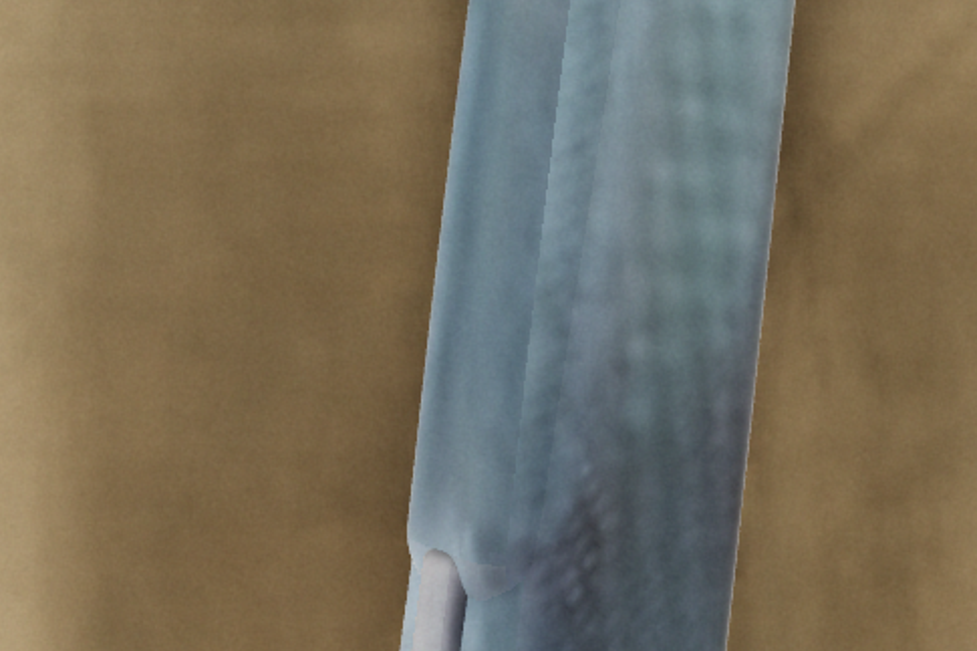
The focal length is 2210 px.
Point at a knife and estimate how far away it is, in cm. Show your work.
Pixel: (607, 381)
Edges: (435, 268), (763, 304)
Size in the image = √((763 − 435)² + (304 − 268)²) = 330 px
True size ≈ 2.2 cm
Depth = focal length × true size / size in the image = 2210 × 2.2 / 330 = 14.7 cm
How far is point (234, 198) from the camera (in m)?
0.172
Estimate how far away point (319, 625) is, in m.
0.183
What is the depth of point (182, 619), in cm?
18.4
